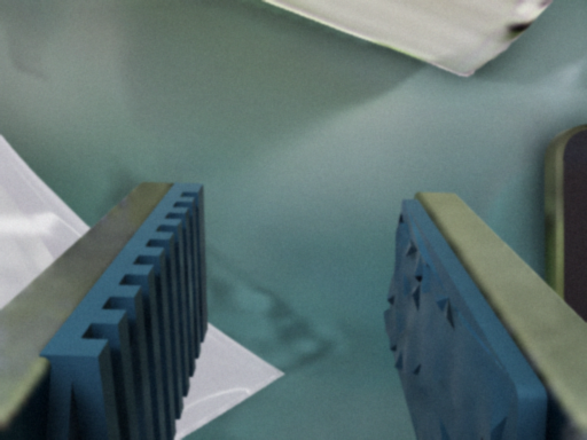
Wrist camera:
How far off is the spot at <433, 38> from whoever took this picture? 163 mm
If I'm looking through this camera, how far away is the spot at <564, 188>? 166 mm
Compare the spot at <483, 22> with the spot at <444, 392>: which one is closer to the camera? the spot at <444, 392>
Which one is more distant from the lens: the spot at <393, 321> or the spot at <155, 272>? the spot at <393, 321>
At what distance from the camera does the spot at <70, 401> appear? 35 mm
